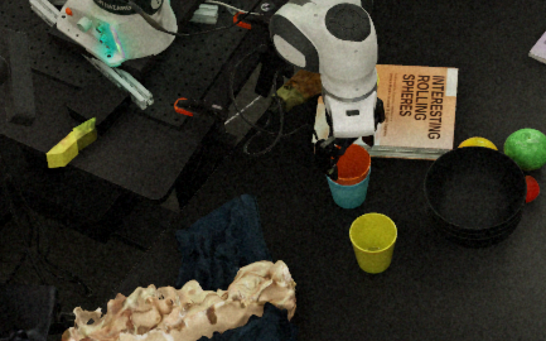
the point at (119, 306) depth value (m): 2.4
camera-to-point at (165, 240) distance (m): 2.5
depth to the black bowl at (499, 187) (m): 2.5
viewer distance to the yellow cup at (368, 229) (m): 2.5
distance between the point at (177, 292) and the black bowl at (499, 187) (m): 0.6
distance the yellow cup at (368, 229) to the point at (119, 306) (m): 0.4
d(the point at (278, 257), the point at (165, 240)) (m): 0.2
